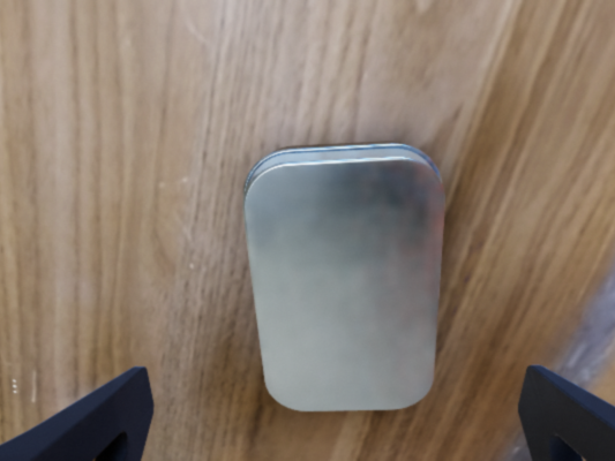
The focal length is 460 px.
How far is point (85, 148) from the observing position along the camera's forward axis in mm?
154

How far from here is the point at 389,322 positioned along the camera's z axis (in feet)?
0.499

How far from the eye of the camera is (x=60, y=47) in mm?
141

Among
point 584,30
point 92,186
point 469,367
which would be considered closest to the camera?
point 584,30

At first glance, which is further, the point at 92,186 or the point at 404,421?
the point at 404,421

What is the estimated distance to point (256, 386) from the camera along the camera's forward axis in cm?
19.4

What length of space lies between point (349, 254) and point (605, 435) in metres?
0.080

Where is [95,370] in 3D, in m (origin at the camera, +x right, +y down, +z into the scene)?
(-0.089, 0.059, 0.194)

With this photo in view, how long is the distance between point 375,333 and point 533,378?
0.059m

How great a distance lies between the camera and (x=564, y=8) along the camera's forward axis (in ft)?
0.431

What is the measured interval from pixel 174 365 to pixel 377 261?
102 mm

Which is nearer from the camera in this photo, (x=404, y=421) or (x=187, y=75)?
(x=187, y=75)

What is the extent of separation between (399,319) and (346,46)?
8.8 centimetres

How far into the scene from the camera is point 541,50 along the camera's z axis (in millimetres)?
136

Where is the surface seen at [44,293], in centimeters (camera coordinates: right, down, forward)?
(-10.2, 2.4, 17.9)

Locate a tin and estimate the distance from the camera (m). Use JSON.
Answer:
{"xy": [344, 327], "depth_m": 0.154}

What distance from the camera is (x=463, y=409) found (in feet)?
0.642

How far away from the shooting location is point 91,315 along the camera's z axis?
0.182 meters
